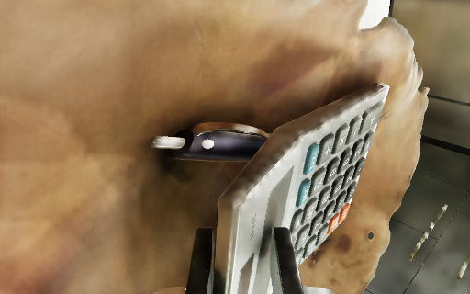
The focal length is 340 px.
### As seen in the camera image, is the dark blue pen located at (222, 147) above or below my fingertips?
Above

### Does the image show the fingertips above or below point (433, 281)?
Above

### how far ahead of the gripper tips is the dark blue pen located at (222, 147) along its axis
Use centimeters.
1.2

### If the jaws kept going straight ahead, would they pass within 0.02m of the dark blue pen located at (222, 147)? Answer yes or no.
No

